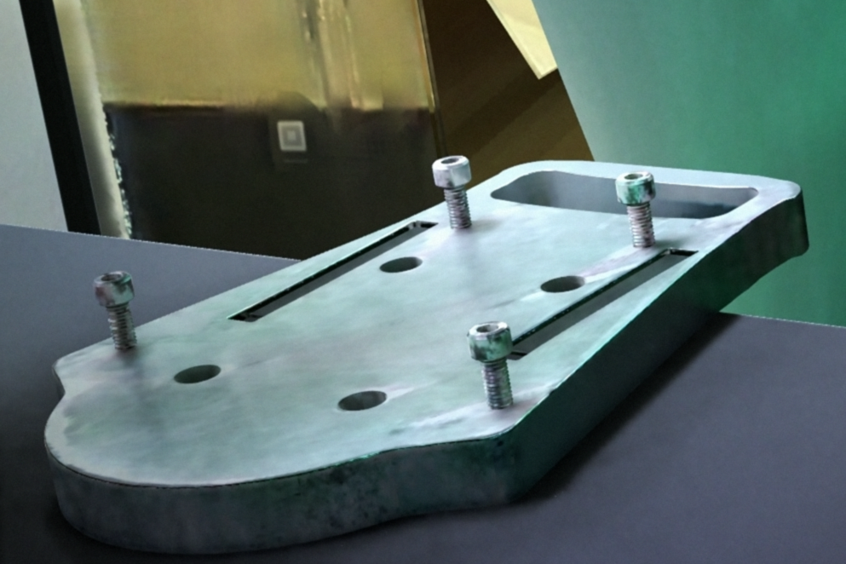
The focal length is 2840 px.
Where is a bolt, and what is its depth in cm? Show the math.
Location: (109, 294)
Endpoints: (110, 272), (126, 349)
Apparent size = √((126 − 110)² + (349 − 272)²) = 79 px
Real size ≈ 2.6 cm
Distance = focal length × real size / apparent size = 2840 × 2.6 / 79 = 93.5 cm
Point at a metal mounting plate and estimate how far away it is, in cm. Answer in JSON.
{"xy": [341, 340], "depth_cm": 90.4}
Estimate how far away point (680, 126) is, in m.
1.26
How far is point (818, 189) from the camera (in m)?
1.06
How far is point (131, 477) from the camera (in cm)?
82.1
